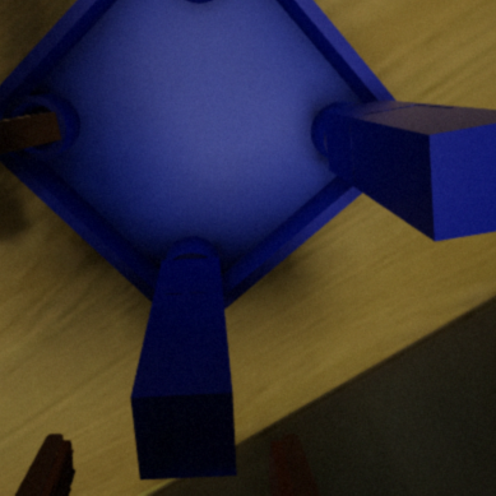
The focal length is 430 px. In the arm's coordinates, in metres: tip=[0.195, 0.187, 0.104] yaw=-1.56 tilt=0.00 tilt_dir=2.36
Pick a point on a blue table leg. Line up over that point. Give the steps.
Blue table leg: at (190, 364)
Going straight down, the gripper lands at: (175, 421)
Gap right in the image ≈ 0.004 m
Gap up in the image ≈ 0.009 m
Image right, in the arm's axes = (cos(yaw), sin(yaw)) = (cos(-1.56), sin(-1.56)) = (0.011, -1.000)
Image up, in the arm's axes = (-sin(yaw), cos(yaw)) = (1.000, 0.011)
Move = gap right · image right + gap up · image up = 0.004 · (0.011, -1.000) + 0.009 · (1.000, 0.011) = (0.009, -0.004) m
Goal = tip + move = (0.195, 0.187) + (0.009, -0.004) = (0.204, 0.183) m
Length of the move = √(0.009² + (-0.004)²) = 0.010 m
Lined up already (within 0.02 m)? 0.010 < 0.02, so yes
